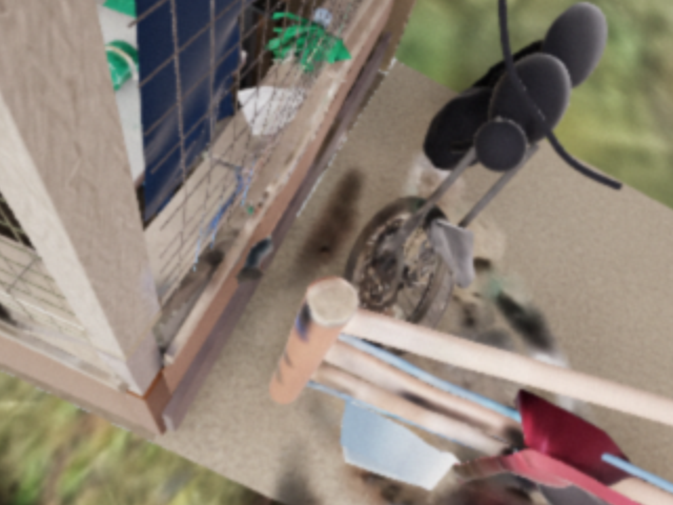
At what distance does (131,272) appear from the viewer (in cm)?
66.5

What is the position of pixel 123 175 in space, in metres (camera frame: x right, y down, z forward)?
(-0.212, -0.078, 0.514)

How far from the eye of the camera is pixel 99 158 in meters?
0.46

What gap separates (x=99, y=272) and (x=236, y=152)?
561 mm

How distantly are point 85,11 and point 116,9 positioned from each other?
111.8 centimetres

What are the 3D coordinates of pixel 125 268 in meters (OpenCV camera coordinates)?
(-0.259, 0.019, 0.638)

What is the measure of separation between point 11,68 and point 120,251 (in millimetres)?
305

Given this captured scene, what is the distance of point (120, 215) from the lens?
55.3 cm

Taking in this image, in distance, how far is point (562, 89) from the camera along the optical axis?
1.51 m

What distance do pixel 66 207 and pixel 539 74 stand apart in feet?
4.78

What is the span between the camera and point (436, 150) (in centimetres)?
186.5

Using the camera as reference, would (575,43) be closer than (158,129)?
No

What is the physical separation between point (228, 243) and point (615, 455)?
45.16 inches

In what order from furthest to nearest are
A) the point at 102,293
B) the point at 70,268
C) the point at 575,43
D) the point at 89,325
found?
the point at 575,43, the point at 89,325, the point at 102,293, the point at 70,268

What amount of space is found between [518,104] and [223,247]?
98.0cm

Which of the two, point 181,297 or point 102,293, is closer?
point 102,293

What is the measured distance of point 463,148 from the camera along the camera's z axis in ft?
5.46

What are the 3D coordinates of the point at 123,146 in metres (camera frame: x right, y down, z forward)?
(-0.200, -0.102, 0.485)

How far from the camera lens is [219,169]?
1.05 m

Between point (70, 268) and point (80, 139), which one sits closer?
point (80, 139)

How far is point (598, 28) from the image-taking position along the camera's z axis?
1844 mm

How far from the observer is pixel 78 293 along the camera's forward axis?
0.62 meters

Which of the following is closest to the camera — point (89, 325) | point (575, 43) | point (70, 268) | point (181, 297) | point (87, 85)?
point (87, 85)
